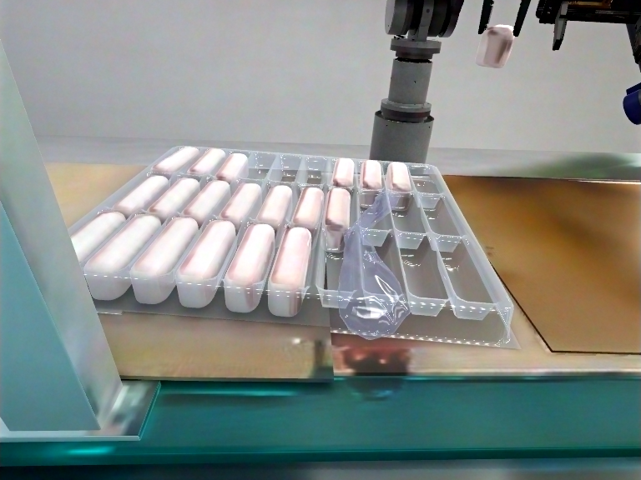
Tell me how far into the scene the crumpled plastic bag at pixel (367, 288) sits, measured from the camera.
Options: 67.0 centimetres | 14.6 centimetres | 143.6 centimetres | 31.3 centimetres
31.3 centimetres

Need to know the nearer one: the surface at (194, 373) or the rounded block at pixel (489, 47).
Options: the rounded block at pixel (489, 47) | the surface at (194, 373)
the surface at (194, 373)

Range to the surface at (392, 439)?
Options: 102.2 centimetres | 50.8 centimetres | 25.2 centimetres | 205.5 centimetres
25.2 centimetres

